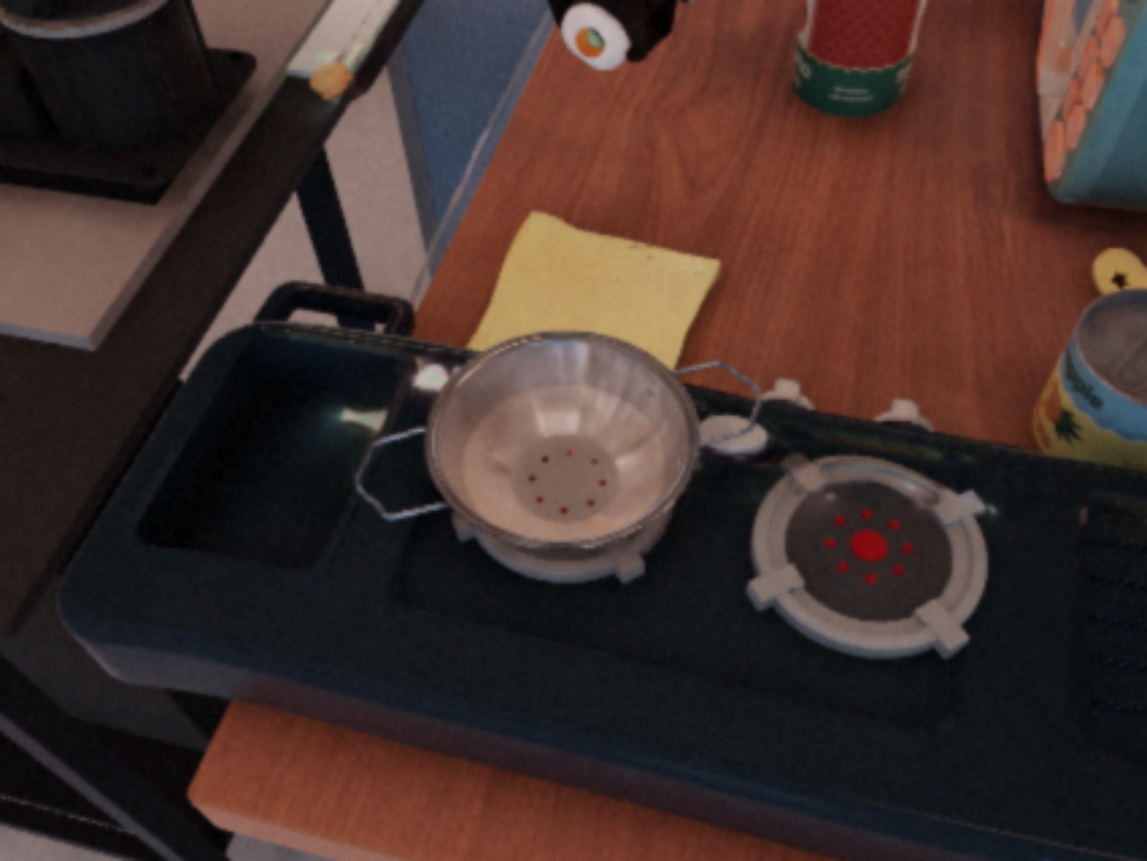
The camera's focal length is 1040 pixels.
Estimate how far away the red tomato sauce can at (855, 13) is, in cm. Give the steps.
True size ≈ 6.3 cm
Endpoints: (801, 8), (922, 20)
Size in pixels = √((922 - 801)² + (20 - 8)²) = 122 px
Depth = focal length × true size / size in pixels = 1040 × 6.3 / 122 = 53.7 cm
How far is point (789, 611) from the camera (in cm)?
35.7
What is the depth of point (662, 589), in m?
0.371
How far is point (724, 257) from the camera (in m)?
0.526
